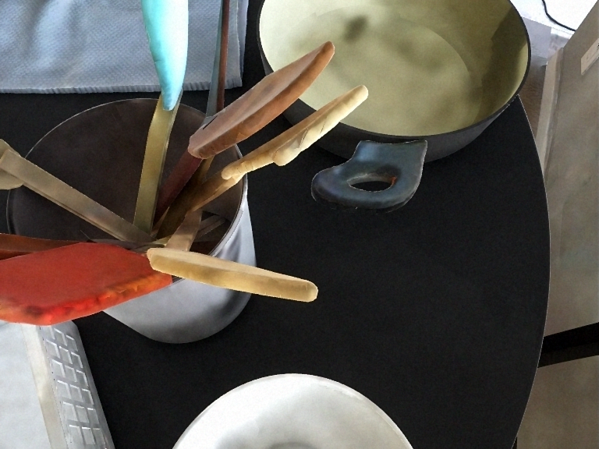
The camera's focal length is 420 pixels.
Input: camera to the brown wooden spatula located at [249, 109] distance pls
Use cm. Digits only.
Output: 17.3
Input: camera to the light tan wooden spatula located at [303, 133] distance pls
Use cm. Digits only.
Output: 12.8
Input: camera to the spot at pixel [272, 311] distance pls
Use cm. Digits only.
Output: 36.7
